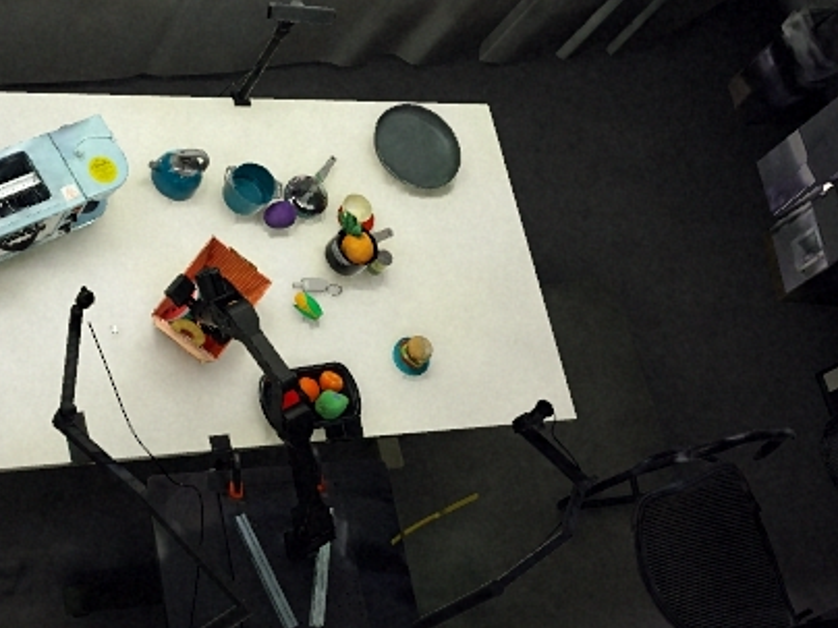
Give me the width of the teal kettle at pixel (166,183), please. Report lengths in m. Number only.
0.12
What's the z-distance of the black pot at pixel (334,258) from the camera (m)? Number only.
3.84
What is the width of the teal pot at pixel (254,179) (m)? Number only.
0.14
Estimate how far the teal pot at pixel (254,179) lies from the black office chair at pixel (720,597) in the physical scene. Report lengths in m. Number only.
1.74
